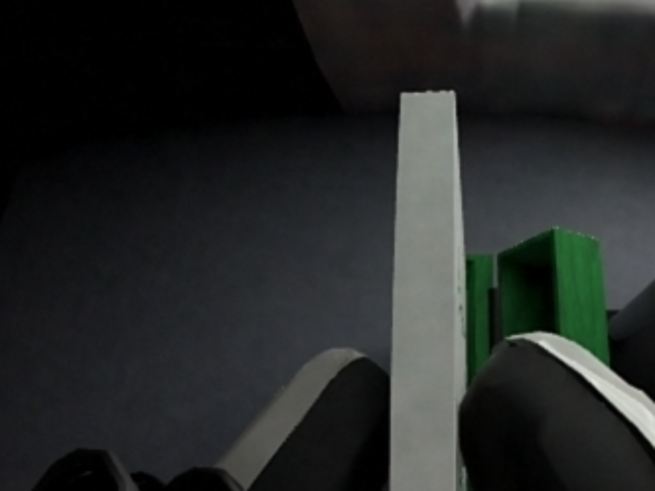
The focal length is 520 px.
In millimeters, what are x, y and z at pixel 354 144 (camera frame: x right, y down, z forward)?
(16, -62, 319)

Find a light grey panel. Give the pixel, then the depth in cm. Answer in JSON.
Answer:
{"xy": [429, 125], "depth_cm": 7.1}

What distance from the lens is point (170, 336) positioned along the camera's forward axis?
310 mm

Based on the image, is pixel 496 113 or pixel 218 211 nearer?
pixel 496 113

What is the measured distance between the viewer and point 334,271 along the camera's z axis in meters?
0.294

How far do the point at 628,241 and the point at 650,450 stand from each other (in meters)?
0.243

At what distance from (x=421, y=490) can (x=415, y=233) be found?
3.3 cm

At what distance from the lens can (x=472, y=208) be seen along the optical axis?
28.4cm

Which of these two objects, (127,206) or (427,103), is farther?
(127,206)

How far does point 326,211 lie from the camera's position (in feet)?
1.011

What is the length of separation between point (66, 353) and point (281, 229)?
0.179 m

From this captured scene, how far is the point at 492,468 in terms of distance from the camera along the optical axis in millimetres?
57

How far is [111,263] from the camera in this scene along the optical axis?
1.123ft

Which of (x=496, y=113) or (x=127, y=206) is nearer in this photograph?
(x=496, y=113)

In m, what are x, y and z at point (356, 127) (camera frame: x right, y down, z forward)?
(0.017, -0.075, 0.324)

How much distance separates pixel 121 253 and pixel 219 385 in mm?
121

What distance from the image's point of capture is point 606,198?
0.263m

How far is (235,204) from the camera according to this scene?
0.328 m
